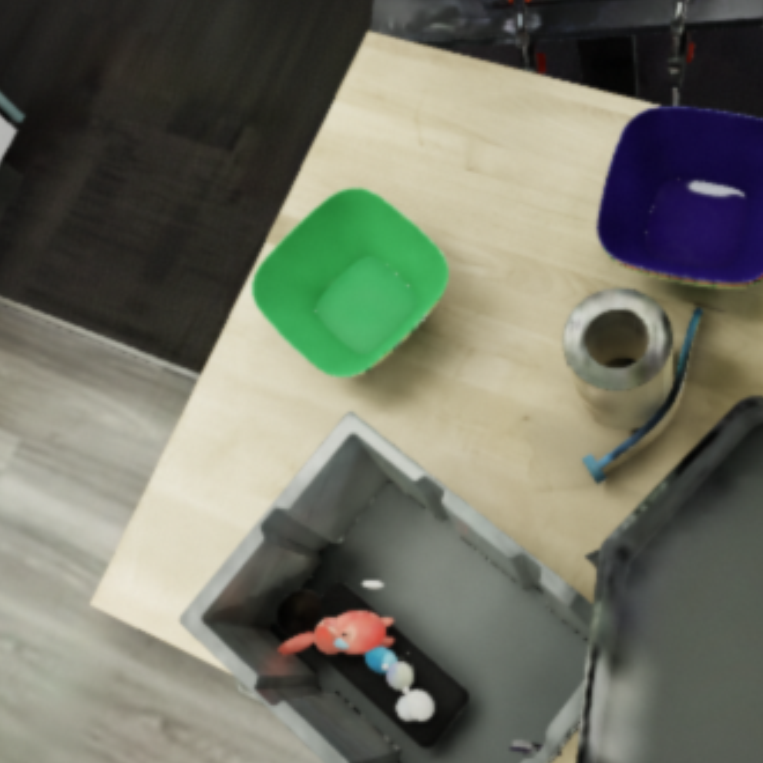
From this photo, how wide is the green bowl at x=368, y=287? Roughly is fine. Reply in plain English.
Best guess: 20 cm.
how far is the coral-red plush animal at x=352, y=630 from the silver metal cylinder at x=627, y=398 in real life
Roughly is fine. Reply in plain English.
About 37 cm apart.
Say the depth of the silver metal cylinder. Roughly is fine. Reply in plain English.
107 cm, roughly.
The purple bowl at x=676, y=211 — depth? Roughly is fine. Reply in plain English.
Close to 123 cm.
